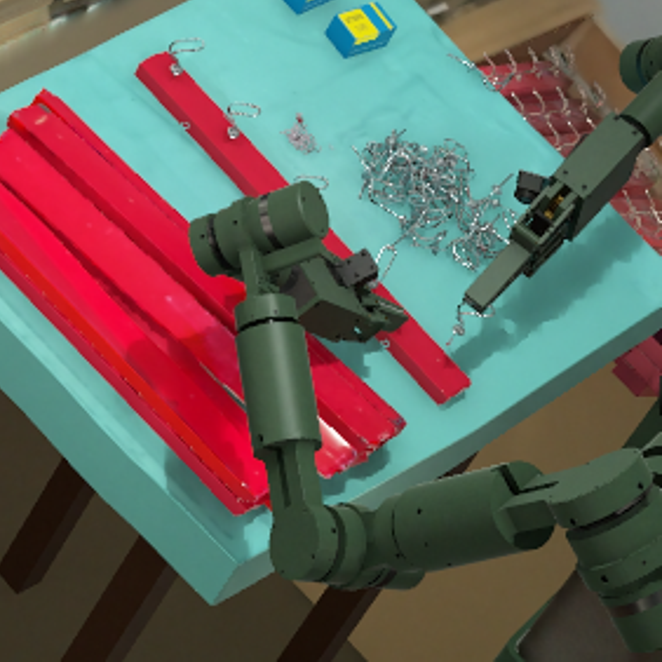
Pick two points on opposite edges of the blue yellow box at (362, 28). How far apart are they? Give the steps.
Actual size ≈ 6.8 cm
Endpoints: (329, 39), (391, 20)
Apparent size = √((391 - 329)² + (39 - 20)²) = 65 px
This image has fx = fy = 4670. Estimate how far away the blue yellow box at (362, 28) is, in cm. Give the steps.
Distance = focal length × actual size / apparent size = 4670 × 6.8 / 65 = 488.6 cm
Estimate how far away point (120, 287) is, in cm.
438.4
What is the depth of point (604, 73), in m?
5.459
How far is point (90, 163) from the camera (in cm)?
443.8
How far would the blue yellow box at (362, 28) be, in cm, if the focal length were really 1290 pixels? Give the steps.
Distance = focal length × actual size / apparent size = 1290 × 6.8 / 65 = 135.0 cm
